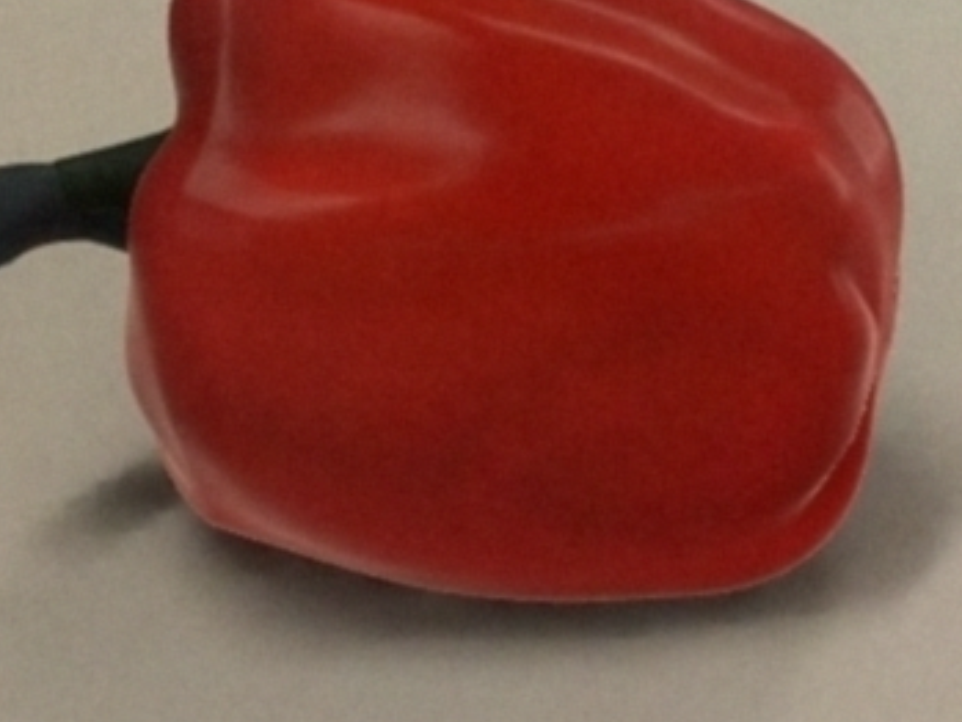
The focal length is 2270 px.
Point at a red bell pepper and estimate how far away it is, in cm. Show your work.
Position in the image: (594, 329)
Edge pixels: (127, 140), (881, 382)
Size in pixels = √((881 - 127)² + (382 - 140)²) = 792 px
Actual size ≈ 8.0 cm
Depth = focal length × actual size / size in pixels = 2270 × 8.0 / 792 = 22.9 cm
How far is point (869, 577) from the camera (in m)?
0.236
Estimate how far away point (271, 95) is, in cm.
21.9
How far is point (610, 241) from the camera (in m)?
0.211
